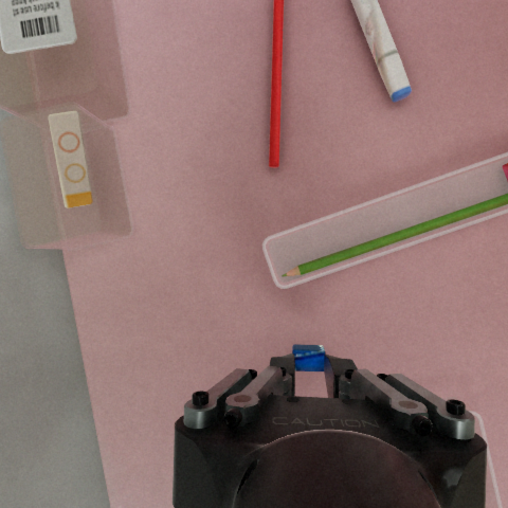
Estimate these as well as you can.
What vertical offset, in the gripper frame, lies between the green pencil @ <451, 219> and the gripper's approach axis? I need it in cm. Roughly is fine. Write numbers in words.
Up by nine centimetres.
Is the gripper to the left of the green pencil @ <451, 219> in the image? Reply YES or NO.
YES.
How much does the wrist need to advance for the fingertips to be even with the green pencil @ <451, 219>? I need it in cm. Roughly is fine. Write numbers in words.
Three centimetres.
